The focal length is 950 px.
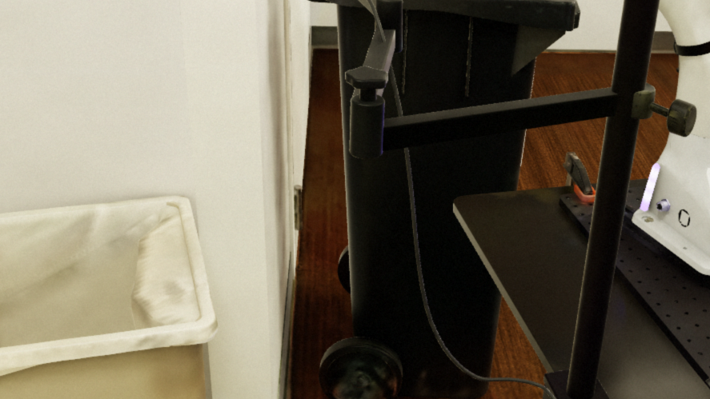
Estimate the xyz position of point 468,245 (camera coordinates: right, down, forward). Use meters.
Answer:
(0.243, 0.099, 2.013)

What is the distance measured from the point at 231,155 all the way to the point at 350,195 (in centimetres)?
39.5

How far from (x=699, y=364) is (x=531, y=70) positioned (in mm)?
880

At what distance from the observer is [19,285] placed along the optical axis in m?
1.679

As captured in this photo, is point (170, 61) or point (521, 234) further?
point (170, 61)

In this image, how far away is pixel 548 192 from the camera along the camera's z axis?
1.449 metres

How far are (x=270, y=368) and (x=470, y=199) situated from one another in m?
0.669

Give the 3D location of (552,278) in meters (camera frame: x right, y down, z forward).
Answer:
(0.262, 0.105, 1.241)

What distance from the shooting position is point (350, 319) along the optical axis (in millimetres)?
2519

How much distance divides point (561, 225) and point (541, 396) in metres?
1.002

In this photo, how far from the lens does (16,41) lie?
1562 millimetres

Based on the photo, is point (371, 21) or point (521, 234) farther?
point (371, 21)

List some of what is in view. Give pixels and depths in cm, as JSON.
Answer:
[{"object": "clamp", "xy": [575, 165], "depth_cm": 143.4}]

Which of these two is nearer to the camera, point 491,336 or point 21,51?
point 21,51

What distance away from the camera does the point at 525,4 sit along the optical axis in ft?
5.586

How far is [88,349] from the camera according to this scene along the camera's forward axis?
132.8cm

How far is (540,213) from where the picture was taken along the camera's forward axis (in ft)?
4.564

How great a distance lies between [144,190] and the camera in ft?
5.565
